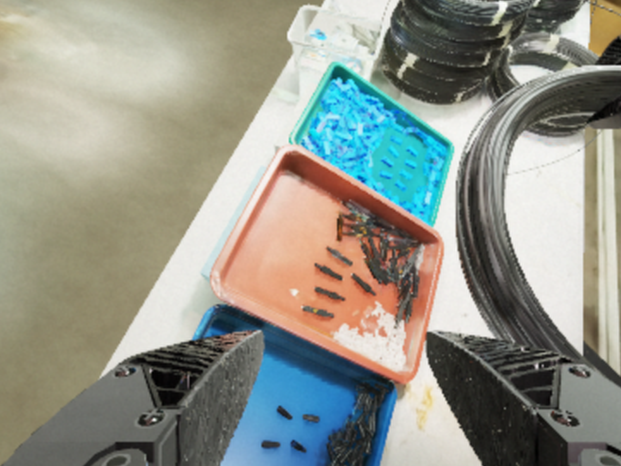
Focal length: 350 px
### Which one is more in the foreground, the point at (217, 344) or the point at (293, 454)?
1: the point at (293, 454)
2: the point at (217, 344)
2

### What is the distance between the camera and the clear plastic box @ (363, 40)?
1: 270 millimetres
2: 1181 millimetres
3: 722 millimetres
4: 441 millimetres
3

### Need to know the nearer one: the point at (484, 57) or the point at (496, 12).
1: the point at (484, 57)
2: the point at (496, 12)
2

### Work out how far the red tray @ (284, 208) is from the camera's viewpoint.
1: 998 millimetres
2: 587 millimetres
2

### Length of the straight line joining the point at (496, 12) and the clear plastic box @ (363, 40)?
1: 708 millimetres
2: 262 millimetres
3: 431 millimetres
4: 1162 millimetres
2

